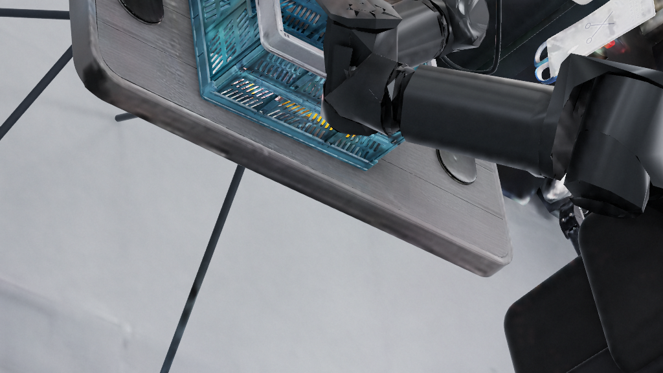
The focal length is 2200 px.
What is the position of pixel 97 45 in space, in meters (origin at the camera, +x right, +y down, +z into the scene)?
(-0.285, -0.172, 2.681)

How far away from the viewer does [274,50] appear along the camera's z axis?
2716 mm

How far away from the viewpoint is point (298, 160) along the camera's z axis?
285.9 cm

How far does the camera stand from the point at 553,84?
4.587 m

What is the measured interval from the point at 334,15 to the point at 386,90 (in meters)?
0.106

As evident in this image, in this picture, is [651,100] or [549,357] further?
[549,357]

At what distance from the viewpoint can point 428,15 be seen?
8.078ft

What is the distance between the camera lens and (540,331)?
2362mm

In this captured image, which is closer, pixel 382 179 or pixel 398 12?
pixel 398 12

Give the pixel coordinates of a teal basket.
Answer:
[265, 39]

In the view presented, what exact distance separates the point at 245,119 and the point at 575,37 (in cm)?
49.0

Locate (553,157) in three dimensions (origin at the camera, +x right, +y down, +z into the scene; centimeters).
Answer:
(21.9, -2.9, 216.7)

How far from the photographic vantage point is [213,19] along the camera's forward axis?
9.254 feet

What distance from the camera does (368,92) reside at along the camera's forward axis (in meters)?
2.238

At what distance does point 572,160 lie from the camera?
2.160m

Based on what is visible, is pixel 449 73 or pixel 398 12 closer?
pixel 449 73

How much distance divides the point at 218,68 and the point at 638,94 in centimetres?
77.6

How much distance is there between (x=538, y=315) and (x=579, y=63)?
13.13 inches
